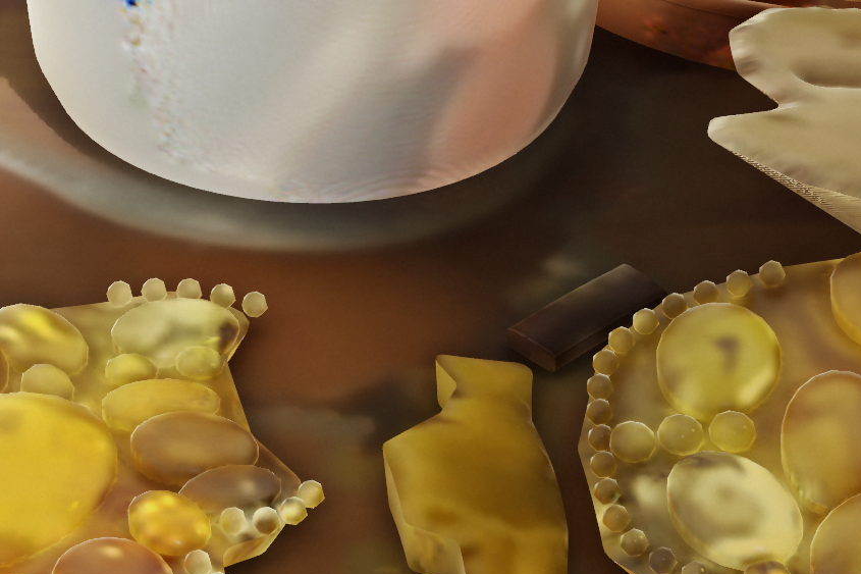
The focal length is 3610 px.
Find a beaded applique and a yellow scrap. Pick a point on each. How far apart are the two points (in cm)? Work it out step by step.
Beaded applique: at (140, 408), depth ≈ 42.1 cm
Yellow scrap: at (497, 541), depth ≈ 40.6 cm
Difference across the image ≈ 4.5 cm
Depth difference = 42.1 - 40.6 = 1.5 cm
Total distance = √(difference across the image² + depth difference²) = √(4.5² + 1.5²) = 4.7 cm
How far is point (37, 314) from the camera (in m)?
0.43
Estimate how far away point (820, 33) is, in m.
0.47
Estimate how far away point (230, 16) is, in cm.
44.0
